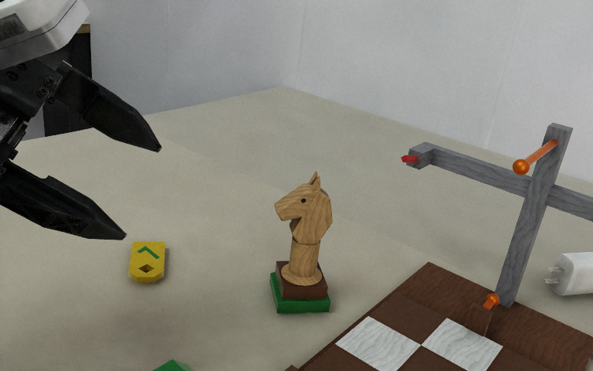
Quick one: depth of the tilted chessboard stand at pixel (x=441, y=327)? -> 44.3 centimetres.
If you measured from the camera, would the tag at pixel (x=155, y=256) or the spot at (x=346, y=14) be closer? -> The tag at pixel (x=155, y=256).
How far does the knight at pixel (x=306, y=279) lie from the point of view of this shot? -> 45.9 centimetres.
